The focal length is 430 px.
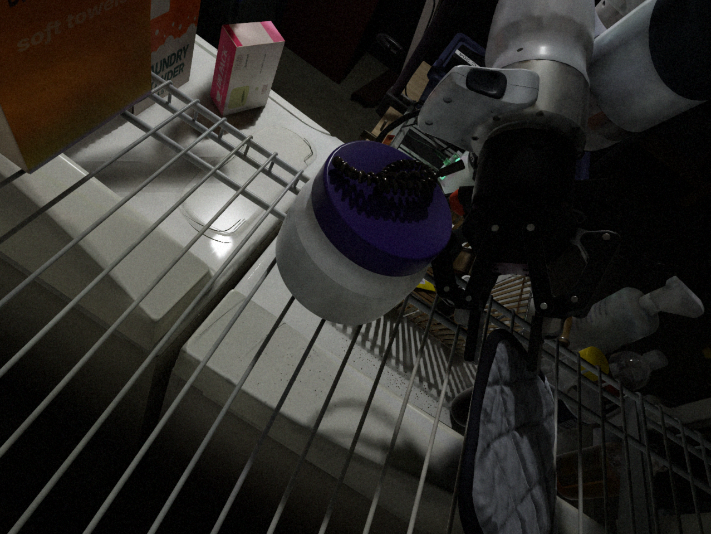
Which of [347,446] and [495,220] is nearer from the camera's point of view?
[495,220]

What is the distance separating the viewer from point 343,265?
0.246 metres

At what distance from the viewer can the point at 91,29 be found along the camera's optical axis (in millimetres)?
225

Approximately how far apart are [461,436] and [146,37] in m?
0.495

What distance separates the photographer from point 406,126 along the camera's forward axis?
1.207 m

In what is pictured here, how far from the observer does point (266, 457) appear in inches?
25.54

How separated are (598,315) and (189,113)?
79.5 centimetres

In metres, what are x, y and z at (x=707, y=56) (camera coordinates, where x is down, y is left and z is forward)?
(-0.146, -0.244, 0.294)

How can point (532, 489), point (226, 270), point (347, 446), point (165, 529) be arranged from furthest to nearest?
point (165, 529) → point (226, 270) → point (347, 446) → point (532, 489)

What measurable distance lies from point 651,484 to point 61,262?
61.0 centimetres

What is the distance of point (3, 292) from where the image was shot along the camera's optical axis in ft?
2.109

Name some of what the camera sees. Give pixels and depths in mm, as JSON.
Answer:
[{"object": "slatted basket", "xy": [516, 306], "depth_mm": 757}, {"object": "pot holder", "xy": [503, 443], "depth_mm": 264}]

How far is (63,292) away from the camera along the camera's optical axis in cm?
51.9

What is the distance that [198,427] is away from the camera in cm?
68.8

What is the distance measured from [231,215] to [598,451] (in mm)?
664

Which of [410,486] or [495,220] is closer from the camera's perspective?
[495,220]

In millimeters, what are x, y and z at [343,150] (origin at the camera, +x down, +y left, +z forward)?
(-71, 7, 257)

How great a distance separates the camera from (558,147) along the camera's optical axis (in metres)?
0.309
